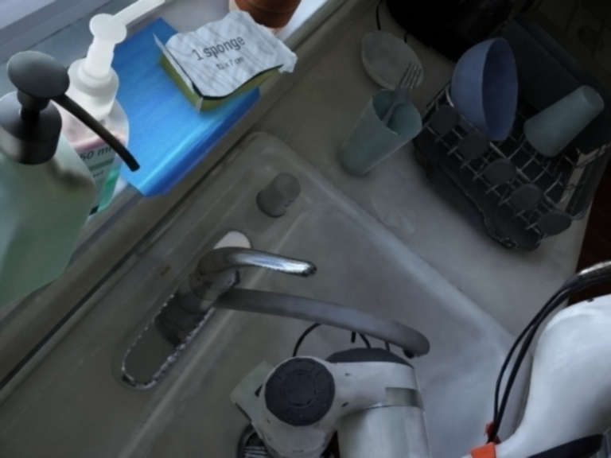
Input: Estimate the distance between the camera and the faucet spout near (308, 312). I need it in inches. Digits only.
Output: 27
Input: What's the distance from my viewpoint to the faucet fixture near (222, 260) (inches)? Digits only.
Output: 26
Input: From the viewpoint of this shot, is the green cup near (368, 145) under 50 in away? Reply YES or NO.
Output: YES
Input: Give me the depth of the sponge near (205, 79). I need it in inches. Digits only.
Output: 22
